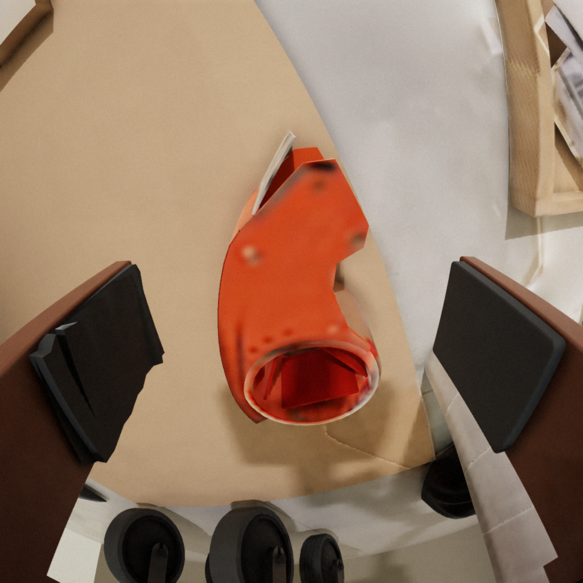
Is it point 354,238 or point 230,350 that's closer to the camera? Comparing point 354,238 and point 230,350, the smaller distance from the camera belongs to point 354,238.
Quick one: point 27,252 or point 579,206, which is farther out from the camera? Of point 579,206 and point 27,252, the camera is farther from point 27,252.
Do you think point 99,205 or point 276,79 is closer to the camera? Looking at point 99,205 and point 276,79, the camera sits closer to point 276,79.
depth of the orange curved casing at 261,303
A rough figure will do. The depth of the orange curved casing at 261,303 is 0.13 m.
If I drew a straight line from the orange curved casing at 261,303 to point 276,79, how long would it be? A rough figure will do. The distance separating the orange curved casing at 261,303 and point 276,79 is roughly 0.11 m.
How far off is point 181,69 from whoever took this picture? A rough figure will do. Point 181,69 lies at roughly 0.12 m from the camera.
